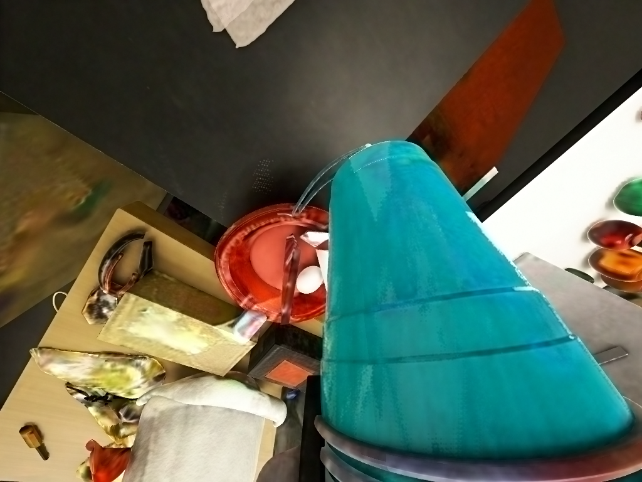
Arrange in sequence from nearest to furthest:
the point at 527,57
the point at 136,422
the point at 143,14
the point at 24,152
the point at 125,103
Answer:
the point at 143,14, the point at 125,103, the point at 24,152, the point at 136,422, the point at 527,57

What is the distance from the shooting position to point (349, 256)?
0.255 ft

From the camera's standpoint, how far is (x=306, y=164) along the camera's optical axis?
0.238m

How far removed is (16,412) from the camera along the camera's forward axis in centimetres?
33.6

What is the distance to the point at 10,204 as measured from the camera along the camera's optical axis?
1.053 feet

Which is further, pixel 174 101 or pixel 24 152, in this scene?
pixel 24 152

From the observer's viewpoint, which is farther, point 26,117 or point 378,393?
point 26,117

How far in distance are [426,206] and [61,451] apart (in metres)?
0.795

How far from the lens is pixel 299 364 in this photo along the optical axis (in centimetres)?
30.1

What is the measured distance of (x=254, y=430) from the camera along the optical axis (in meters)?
0.292

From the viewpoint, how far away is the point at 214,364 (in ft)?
0.919

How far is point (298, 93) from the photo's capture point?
0.205 m

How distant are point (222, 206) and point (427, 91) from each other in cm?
27.2

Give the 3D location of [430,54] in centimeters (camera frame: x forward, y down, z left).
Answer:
(20.5, -19.2, -11.3)

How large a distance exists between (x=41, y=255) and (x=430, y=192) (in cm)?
80.1

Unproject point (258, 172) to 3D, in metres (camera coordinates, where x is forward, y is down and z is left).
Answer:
(0.235, -0.081, 0.074)

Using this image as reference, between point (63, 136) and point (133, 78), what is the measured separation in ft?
0.912
